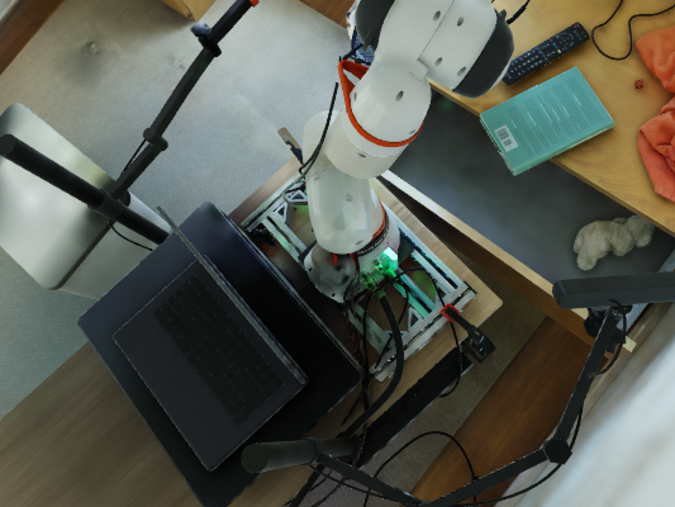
Along the viewing direction, how far away is the laptop seen at x=213, y=339?
(A) 3.87 m
(B) 6.84 m
(C) 2.19 m
(D) 1.24 m
(D)
So how far away from us is the teal book seen at x=527, y=127 in this picture?
(A) 0.46 m
(B) 0.66 m
(C) 0.96 m
(D) 1.38 m
(D)
Estimate the camera's range to the black remote control seen at x=523, y=62.
(A) 2.09 m
(B) 1.42 m
(C) 3.08 m
(D) 0.96 m
(B)
What's the camera depth reading for the plush toy seen at x=590, y=245?
(A) 2.22 m
(B) 1.47 m
(C) 3.36 m
(D) 0.97 m
(B)
